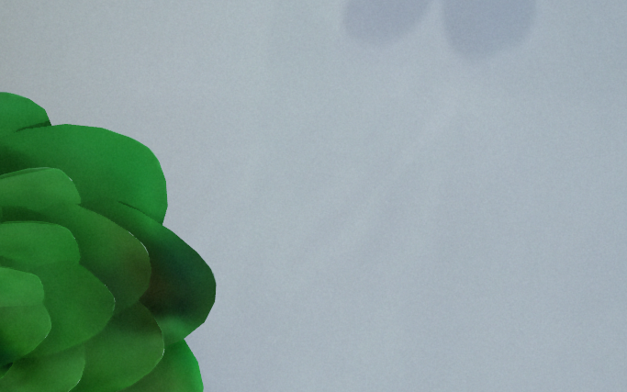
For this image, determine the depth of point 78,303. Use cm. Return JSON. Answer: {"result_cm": 12.6}
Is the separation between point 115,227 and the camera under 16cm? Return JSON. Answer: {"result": true}
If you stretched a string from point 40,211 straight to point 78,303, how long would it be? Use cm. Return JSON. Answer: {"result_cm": 1.2}
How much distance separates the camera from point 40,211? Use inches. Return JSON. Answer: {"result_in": 4.8}
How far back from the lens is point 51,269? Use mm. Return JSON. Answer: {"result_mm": 125}
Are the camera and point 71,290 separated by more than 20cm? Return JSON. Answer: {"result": false}
